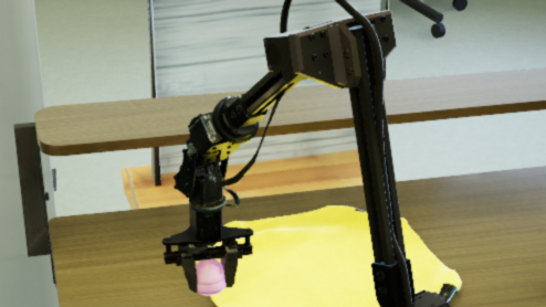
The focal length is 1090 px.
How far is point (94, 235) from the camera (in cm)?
144.0
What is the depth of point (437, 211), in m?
1.47
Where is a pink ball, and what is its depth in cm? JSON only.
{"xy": [212, 275], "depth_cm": 121.1}
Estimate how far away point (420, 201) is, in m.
1.50
